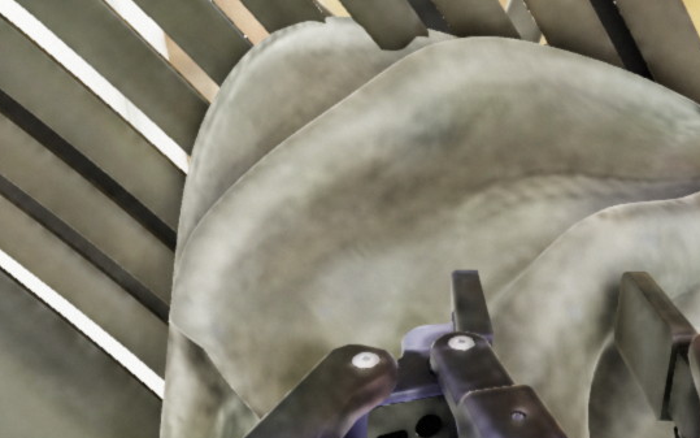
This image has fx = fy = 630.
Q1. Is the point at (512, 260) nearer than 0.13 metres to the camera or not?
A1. No

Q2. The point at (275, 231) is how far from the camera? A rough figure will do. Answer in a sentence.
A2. The camera's distance to the point at (275, 231) comes out to 0.21 metres.

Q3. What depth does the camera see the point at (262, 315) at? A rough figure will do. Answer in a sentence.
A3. The depth of the point at (262, 315) is 0.22 metres.

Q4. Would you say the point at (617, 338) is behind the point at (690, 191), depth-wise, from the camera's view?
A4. No

